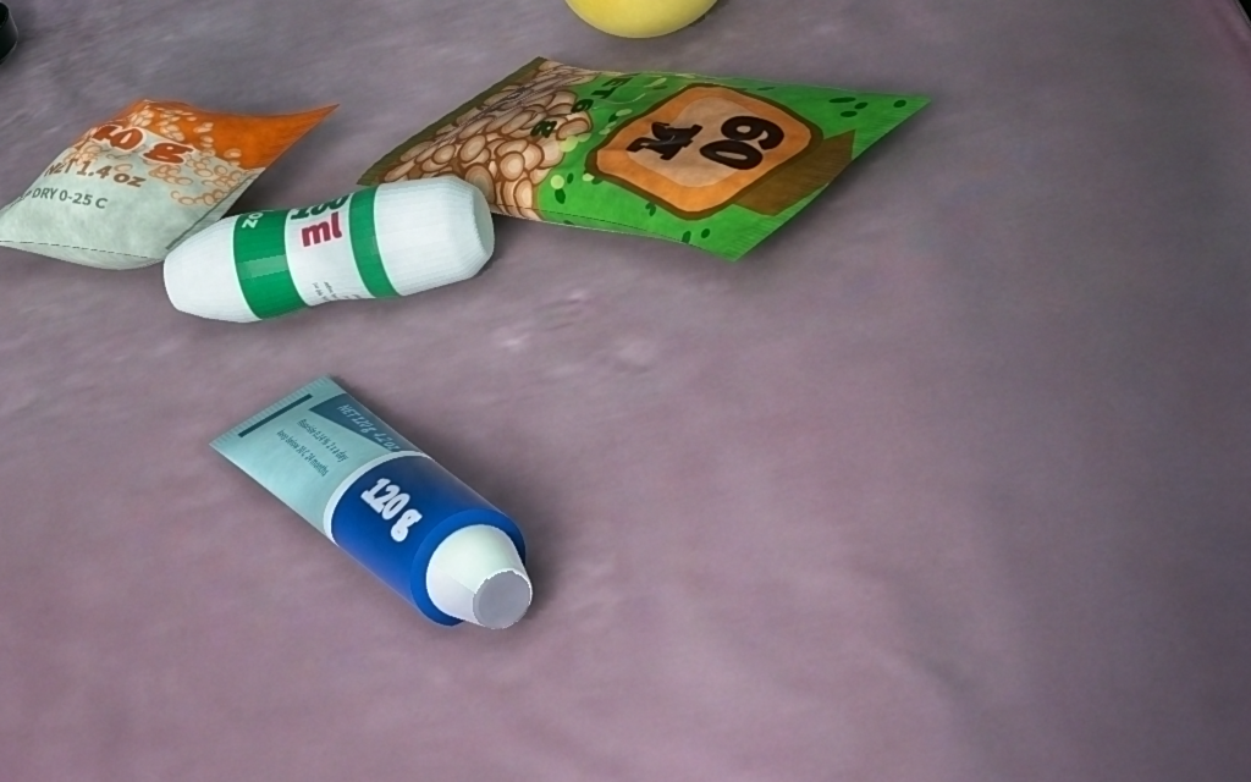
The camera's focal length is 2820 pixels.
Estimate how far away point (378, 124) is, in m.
1.119
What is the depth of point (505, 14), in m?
1.179
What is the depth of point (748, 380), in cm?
88.0
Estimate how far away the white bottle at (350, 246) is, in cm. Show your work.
Physical size: about 11.2 cm
Endpoints: (179, 276), (492, 222)
Size in pixels = sqrt((492 - 179)^2 + (276 - 222)^2) = 318 px
Depth = focal length * physical size / size in pixels = 2820 * 11.2 / 318 = 99.3 cm
